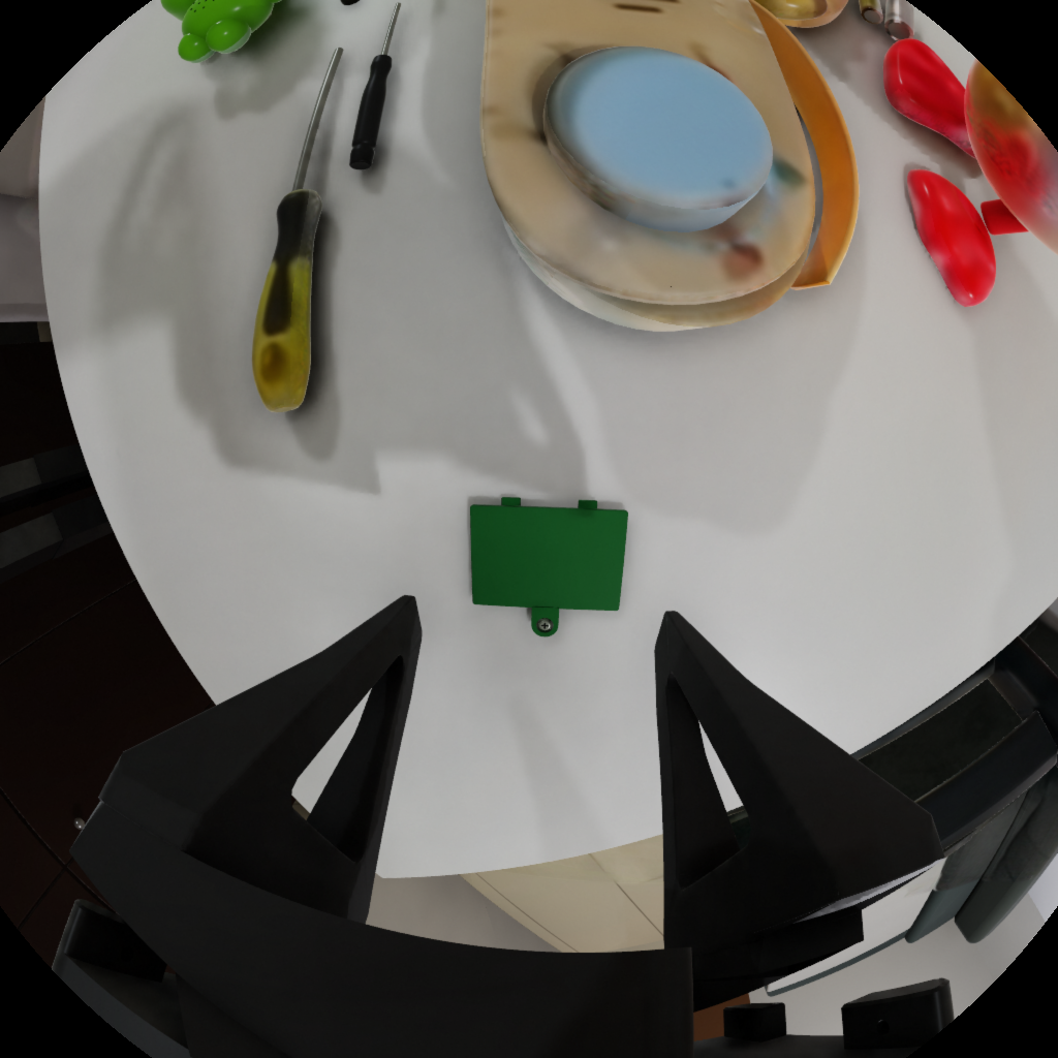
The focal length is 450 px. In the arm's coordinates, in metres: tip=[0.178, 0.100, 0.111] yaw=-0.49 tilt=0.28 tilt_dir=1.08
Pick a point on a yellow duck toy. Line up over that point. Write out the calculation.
Yellow duck toy: pixel (944, 242)
Going straight down, the gripper lands at: (543, 574)
Offset right in the picture ≈ 0.138 m
Offset up in the picture ≈ 0.130 m
Picture right, in the arm's axes = (cos(yaw), sin(yaw)) = (cos(-0.49), sin(-0.49)) = (0.882, -0.471)
Picture up, in the arm's axes = (-sin(yaw), cos(yaw)) = (0.471, 0.882)
Move = offset right * picture right + offset up * picture up = 0.138 * (0.882, -0.471) + 0.130 * (0.471, 0.882) = (0.183, 0.050) m
New position = tip + move = (0.178, 0.100) + (0.183, 0.050) = (0.361, 0.150) m
Length of the move = sqrt(0.183^2 + 0.050^2) = 0.190 m
Already lined up (within 0.02 m)? 0.190 >= 0.02, so no
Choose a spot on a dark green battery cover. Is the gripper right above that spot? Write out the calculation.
Dark green battery cover: pixel (574, 547)
Going straight down, the gripper lands at: (543, 574)
Offset right in the picture ≈ 0.010 m
Offset up in the picture ≈ 0.010 m
Picture right, in the arm's axes = (cos(yaw), sin(yaw)) = (cos(-0.49), sin(-0.49)) = (0.882, -0.471)
Picture up, in the arm's axes = (-sin(yaw), cos(yaw)) = (0.471, 0.882)
Move = offset right * picture right + offset up * picture up = 0.010 * (0.882, -0.471) + 0.010 * (0.471, 0.882) = (0.014, 0.004) m
New position = tip + move = (0.178, 0.100) + (0.014, 0.004) = (0.192, 0.104) m
Length of the move = sqrt(0.014^2 + 0.004^2) = 0.015 m
Lined up (within 0.02 m)? 0.015 < 0.02, so yes
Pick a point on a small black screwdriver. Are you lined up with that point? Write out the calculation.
Small black screwdriver: pixel (366, 114)
Going straight down, the gripper lands at: (543, 574)
Offset right in the picture ≈ -0.059 m
Offset up in the picture ≈ 0.147 m
Picture right, in the arm's axes = (cos(yaw), sin(yaw)) = (cos(-0.49), sin(-0.49)) = (0.882, -0.471)
Picture up, in the arm's axes = (-sin(yaw), cos(yaw)) = (0.471, 0.882)
Move = offset right * picture right + offset up * picture up = -0.059 * (0.882, -0.471) + 0.147 * (0.471, 0.882) = (0.017, 0.157) m
New position = tip + move = (0.178, 0.100) + (0.017, 0.157) = (0.195, 0.257) m
Length of the move = sqrt(0.017^2 + 0.157^2) = 0.158 m
Lined up (within 0.02 m)? 0.158 >= 0.02, so no
